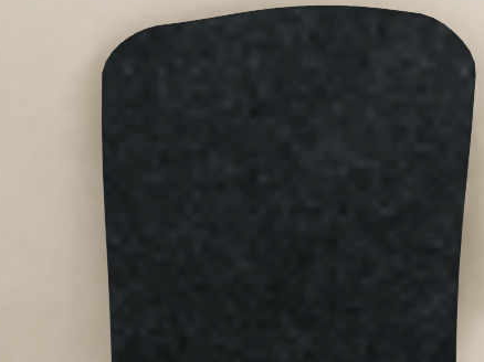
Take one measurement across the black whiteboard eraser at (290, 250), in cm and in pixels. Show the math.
Physical size ≈ 5.3 cm
Edges: (106, 250), (460, 250)
Size in the image = 460 - 106 = 354 px
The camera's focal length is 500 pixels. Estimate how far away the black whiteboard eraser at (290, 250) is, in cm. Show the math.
Depth = focal length × physical size / size in the image = 500 × 5.3 / 354 = 7.5 cm
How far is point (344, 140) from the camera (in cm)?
7.2
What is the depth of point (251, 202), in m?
0.07
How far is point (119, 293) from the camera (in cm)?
7.5
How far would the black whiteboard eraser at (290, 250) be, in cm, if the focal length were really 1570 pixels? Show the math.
Depth = focal length × physical size / size in the image = 1570 × 5.3 / 354 = 23.5 cm
